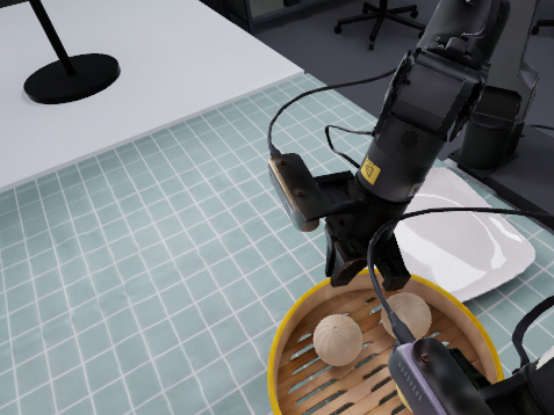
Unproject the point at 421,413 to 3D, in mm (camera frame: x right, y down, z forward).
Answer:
(89, 126, 248)

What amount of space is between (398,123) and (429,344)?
0.166 m

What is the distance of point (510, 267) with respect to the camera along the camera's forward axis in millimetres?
549

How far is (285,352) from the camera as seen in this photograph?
44.7 centimetres

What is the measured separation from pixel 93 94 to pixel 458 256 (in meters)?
0.940

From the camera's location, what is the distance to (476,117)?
0.639m

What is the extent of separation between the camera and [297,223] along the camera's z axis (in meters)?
0.362

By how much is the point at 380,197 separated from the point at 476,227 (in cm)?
33.0

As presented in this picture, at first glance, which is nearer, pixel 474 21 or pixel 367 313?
pixel 474 21

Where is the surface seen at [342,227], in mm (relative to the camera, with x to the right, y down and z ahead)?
(61, 19, 381)

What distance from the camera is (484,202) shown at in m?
0.629

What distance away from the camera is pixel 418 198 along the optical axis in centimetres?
67.1

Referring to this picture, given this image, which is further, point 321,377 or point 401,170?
point 321,377

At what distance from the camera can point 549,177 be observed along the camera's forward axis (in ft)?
2.156

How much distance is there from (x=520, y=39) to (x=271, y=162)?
1.273 ft

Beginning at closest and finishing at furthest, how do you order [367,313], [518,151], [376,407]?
[376,407] → [367,313] → [518,151]

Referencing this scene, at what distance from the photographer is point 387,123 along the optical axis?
331 millimetres

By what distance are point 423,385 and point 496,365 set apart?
6.61 inches

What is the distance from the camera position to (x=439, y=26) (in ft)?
1.032

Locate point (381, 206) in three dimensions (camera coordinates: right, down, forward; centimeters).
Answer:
(9.3, 0.0, 36.1)

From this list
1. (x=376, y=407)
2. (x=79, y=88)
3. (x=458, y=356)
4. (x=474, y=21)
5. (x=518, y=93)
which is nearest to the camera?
(x=474, y=21)

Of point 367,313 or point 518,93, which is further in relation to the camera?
point 518,93

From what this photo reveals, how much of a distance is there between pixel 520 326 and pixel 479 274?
9.91 inches
